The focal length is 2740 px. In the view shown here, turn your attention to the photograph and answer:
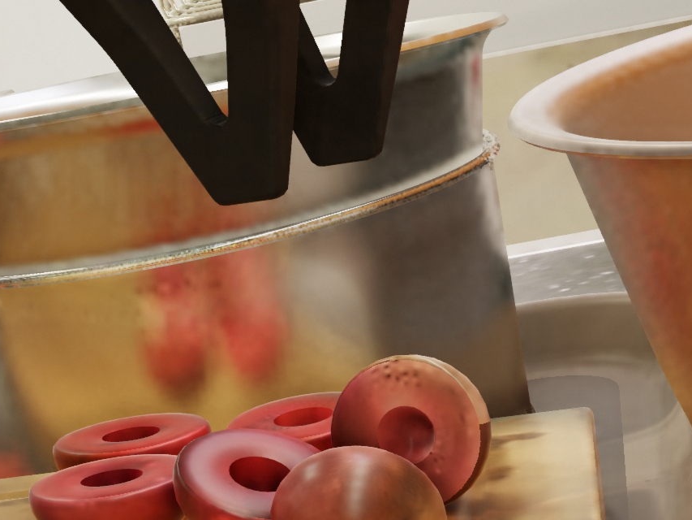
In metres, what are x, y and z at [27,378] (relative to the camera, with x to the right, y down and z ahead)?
(-0.079, 0.029, 0.674)

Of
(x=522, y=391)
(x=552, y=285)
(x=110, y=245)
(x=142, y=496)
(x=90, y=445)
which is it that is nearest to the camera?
(x=142, y=496)

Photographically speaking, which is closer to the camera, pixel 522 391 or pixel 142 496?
pixel 142 496

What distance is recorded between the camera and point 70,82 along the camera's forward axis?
807mm

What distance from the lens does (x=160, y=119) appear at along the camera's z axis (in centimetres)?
48.2

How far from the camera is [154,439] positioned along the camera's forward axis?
2.008 ft

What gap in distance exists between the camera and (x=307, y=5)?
2.174 metres

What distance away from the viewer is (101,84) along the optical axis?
807 mm

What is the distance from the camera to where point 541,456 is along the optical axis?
615 millimetres

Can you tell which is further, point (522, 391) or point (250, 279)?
point (522, 391)

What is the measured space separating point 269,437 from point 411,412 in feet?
0.104

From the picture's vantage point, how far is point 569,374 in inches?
30.94

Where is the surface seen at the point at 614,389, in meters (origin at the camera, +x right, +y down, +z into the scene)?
(0.074, 0.036, 0.758)

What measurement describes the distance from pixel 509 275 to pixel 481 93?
1.92 inches

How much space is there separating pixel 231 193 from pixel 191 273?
0.576ft

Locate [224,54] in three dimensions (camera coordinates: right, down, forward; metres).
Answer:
(-0.036, -0.061, 0.812)

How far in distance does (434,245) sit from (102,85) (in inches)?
6.44

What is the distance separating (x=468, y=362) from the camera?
692mm

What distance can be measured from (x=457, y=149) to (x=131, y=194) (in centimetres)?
9.1

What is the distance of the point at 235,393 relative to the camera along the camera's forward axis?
2.169 ft

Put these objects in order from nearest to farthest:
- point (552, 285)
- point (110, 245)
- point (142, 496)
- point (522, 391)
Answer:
point (142, 496), point (110, 245), point (522, 391), point (552, 285)

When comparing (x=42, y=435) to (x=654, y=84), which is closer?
(x=654, y=84)
